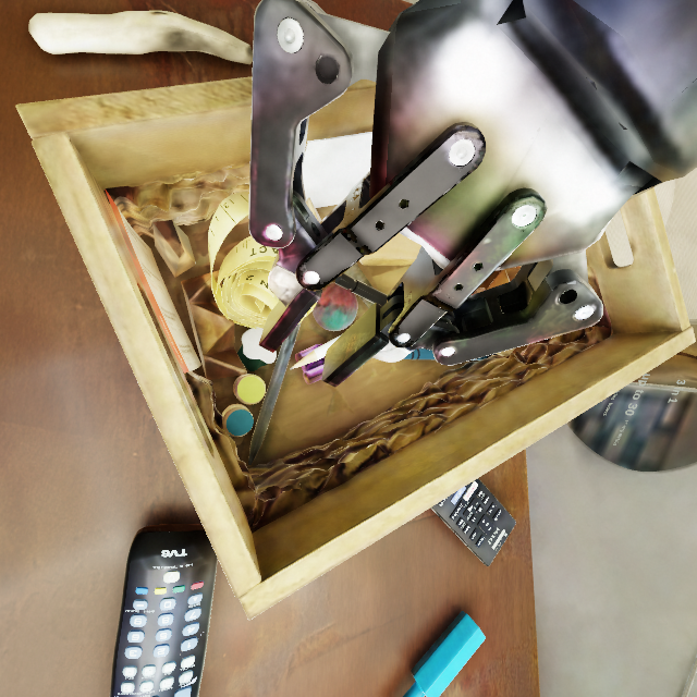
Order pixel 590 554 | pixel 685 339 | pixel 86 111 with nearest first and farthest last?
pixel 86 111 → pixel 685 339 → pixel 590 554

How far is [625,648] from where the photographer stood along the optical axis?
346 mm

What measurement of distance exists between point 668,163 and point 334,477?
17.7cm

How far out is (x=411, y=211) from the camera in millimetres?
102

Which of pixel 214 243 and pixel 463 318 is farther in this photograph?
pixel 214 243

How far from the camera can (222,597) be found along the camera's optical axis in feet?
0.802

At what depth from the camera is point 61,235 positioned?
0.719ft

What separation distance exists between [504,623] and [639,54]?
0.404 m

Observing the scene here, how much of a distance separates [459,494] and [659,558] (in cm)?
25.8

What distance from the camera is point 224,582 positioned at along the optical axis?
0.805 feet

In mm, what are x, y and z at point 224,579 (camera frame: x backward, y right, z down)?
(-245, -82, 154)

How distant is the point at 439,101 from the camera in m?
0.090

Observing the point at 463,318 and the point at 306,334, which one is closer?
the point at 463,318

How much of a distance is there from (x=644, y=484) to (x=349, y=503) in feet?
1.391

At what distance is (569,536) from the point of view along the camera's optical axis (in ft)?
1.446

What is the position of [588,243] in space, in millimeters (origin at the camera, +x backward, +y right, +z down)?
(-112, 73, -32)

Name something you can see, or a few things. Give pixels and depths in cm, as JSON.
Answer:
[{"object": "driftwood stick", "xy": [90, 32], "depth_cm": 21.5}, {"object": "peg", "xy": [255, 392], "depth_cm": 22.5}]

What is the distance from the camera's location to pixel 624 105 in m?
0.069
